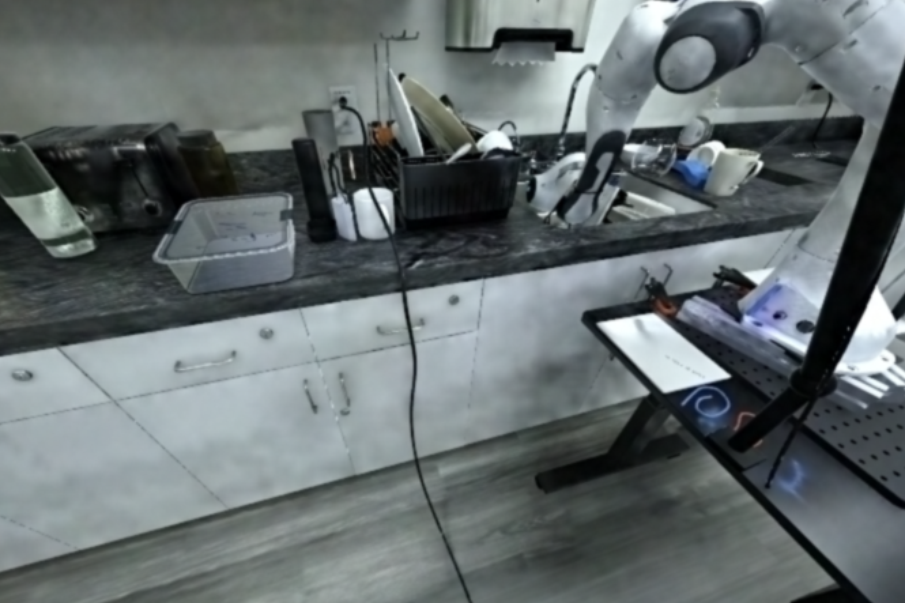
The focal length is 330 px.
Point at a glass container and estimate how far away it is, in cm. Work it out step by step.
Position in the image: (44, 215)
Edge pixels: (11, 206), (48, 175)
Size in the image = √((48 − 11)² + (206 − 175)²) = 48 px
Actual size ≈ 8.7 cm
Depth = focal length × actual size ÷ size in the image = 330 × 8.7 ÷ 48 = 59.8 cm
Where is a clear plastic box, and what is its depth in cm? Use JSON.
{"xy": [245, 230], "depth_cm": 61.0}
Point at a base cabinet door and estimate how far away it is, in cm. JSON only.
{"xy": [116, 477], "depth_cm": 80.4}
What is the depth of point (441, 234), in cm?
77.8
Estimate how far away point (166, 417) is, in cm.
72.8
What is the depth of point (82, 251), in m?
0.694
